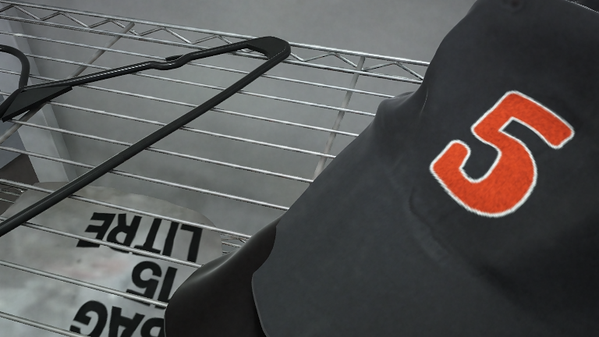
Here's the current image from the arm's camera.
The distance between the lens and the point at (310, 147) is 36.5 in.
The distance between the lens and the clothes hanger @ (263, 44) is 19.7 in.
The distance between the lens and the point at (533, 139) is 7.7 in.
